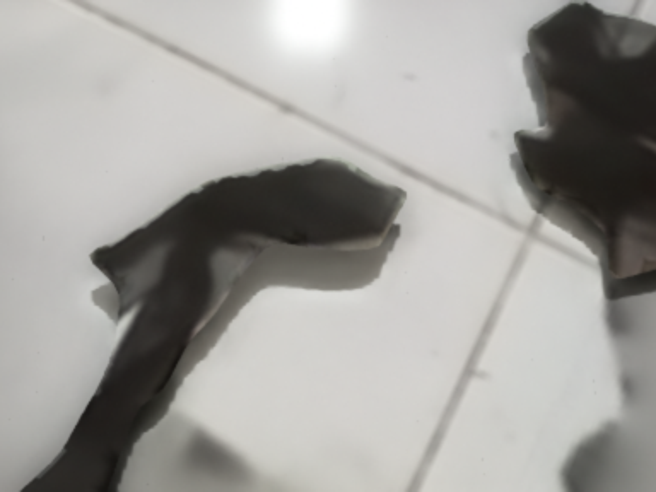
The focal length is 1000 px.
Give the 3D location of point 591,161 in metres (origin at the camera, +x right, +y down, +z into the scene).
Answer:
(0.126, -0.041, 0.480)

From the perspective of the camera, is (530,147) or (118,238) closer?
(118,238)

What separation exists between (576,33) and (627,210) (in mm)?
98

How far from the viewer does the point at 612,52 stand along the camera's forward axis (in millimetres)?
500

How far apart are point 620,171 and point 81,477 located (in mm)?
283

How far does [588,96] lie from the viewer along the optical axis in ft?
1.614

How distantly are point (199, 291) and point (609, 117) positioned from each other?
0.708 ft

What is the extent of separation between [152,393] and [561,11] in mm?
281

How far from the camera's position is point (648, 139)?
484mm

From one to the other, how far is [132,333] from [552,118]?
0.228 metres

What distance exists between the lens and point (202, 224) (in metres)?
0.450

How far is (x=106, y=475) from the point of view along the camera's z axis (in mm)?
419

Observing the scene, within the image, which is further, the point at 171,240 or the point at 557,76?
the point at 557,76

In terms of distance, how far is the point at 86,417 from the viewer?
42.6 cm

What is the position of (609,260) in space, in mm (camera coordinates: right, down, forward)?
(133, 7, 476)

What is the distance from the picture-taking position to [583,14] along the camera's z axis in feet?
1.679

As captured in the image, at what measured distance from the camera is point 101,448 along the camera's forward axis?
42.1cm

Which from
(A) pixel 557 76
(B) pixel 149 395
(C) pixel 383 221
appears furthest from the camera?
(A) pixel 557 76

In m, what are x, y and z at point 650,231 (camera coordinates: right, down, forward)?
(0.152, -0.007, 0.473)

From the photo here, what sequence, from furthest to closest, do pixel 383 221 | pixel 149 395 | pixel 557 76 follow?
pixel 557 76
pixel 383 221
pixel 149 395

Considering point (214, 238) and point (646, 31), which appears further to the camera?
point (646, 31)

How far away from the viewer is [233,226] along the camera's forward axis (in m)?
0.451

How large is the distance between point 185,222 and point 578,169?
188mm
